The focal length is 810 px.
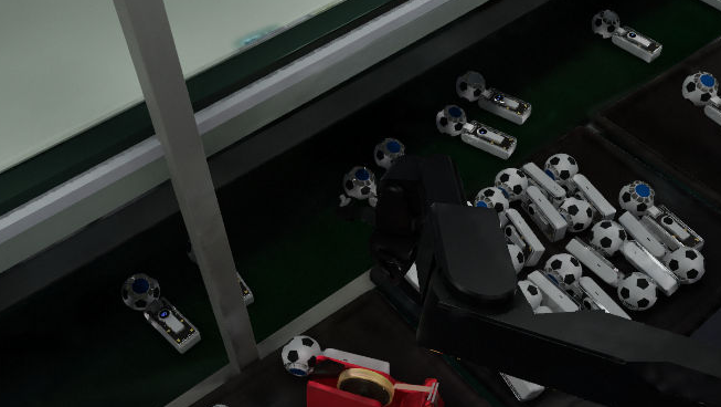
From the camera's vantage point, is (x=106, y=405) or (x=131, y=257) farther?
(x=131, y=257)

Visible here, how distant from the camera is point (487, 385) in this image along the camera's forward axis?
4.178 ft

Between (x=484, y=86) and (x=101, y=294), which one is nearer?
(x=101, y=294)

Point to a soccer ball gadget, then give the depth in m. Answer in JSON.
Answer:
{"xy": [611, 237], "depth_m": 1.399}

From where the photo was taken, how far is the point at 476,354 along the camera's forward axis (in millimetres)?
853

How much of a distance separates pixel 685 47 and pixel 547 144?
0.478 m

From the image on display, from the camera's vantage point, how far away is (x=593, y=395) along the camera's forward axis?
2.738 feet

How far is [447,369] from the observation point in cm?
129.4

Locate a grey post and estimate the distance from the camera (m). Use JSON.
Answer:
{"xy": [148, 55], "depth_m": 0.849}

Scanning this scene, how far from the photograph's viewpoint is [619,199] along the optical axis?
148.9 cm

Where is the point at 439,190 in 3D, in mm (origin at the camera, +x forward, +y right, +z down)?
(1024, 101, -16)

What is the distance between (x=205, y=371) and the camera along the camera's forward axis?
1.340m

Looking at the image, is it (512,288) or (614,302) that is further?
(614,302)

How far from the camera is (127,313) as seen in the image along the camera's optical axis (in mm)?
1429

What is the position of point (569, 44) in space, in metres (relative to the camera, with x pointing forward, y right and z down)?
(1.886, 0.489, -0.371)

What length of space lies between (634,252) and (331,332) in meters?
0.537

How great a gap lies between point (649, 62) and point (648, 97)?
0.137m

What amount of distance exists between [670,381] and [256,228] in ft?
2.985

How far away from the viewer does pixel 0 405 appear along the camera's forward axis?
131.8cm
